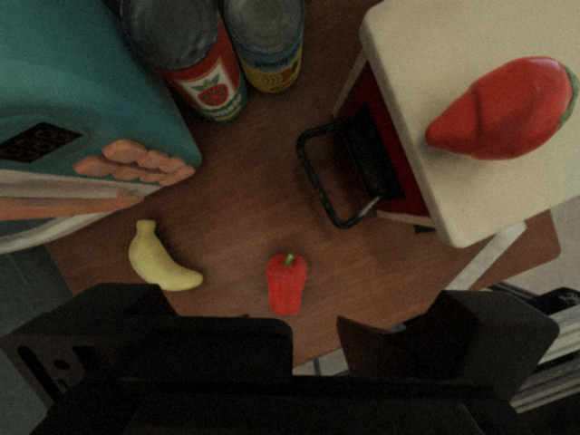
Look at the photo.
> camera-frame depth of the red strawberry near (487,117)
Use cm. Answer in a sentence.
The z-distance from the camera to the red strawberry near (487,117) is 6.9cm.
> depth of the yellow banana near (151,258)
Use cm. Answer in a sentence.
The z-distance from the camera to the yellow banana near (151,258) is 18.2cm.
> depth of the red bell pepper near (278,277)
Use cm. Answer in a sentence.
The z-distance from the camera to the red bell pepper near (278,277) is 16.7cm.
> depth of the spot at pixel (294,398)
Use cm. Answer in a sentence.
The z-distance from the camera to the spot at pixel (294,398) is 2.5cm.
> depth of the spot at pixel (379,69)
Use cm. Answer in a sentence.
The z-distance from the camera to the spot at pixel (379,69) is 9.7cm.
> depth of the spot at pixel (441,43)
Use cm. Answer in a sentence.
The z-distance from the camera to the spot at pixel (441,43) is 9.3cm.
